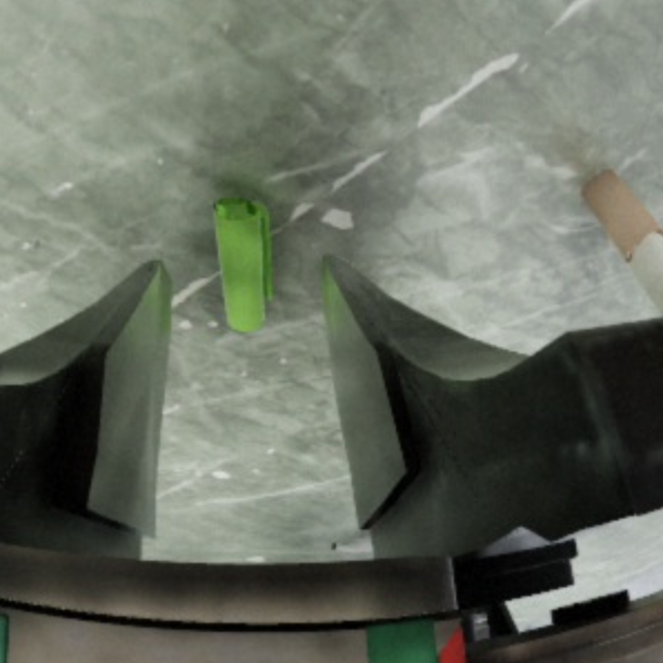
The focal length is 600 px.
Prompt: I'd like the distance from the camera to the green pen cap at pixel <248, 239>. Answer in centimeters.
Response: 14.6

Prompt: i need the depth for the brown pen cap at pixel <628, 214>
Answer in centimeters.
Response: 14.4

Prompt: closest to cam between the spot at pixel <152, 176> and the spot at pixel <566, 601>?
Response: spot at pixel <152, 176>

Prompt: What distance separates the spot at pixel <41, 526> from the camera, in centimeters?
Response: 6.7

Prompt: Distance of the spot at pixel <635, 441> from the lens, in centimeters?
Response: 3.3

Prompt: Find the distance between the spot at pixel <437, 543> and the camera. Answer in centimeters.
Response: 7.4

